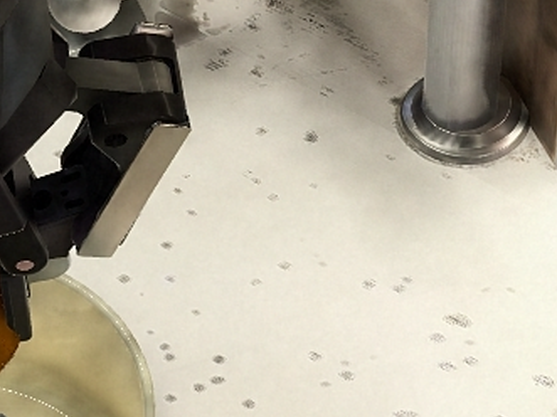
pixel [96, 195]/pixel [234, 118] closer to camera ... pixel [96, 195]
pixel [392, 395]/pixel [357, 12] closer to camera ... pixel [392, 395]
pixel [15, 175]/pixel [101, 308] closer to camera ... pixel [15, 175]
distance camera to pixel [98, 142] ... 54.8 cm
